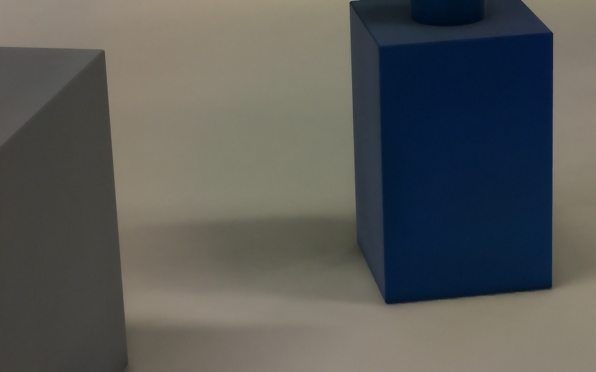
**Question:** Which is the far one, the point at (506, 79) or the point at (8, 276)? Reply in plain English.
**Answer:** Between the point at (506, 79) and the point at (8, 276), the one lying at greater depth is the point at (506, 79).

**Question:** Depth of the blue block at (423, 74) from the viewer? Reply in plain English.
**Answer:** From where the picture was taken, the blue block at (423, 74) is about 0.506 meters away.

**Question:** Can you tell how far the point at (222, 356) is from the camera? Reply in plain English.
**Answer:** The estimated depth of the point at (222, 356) from the camera is 0.501 meters.

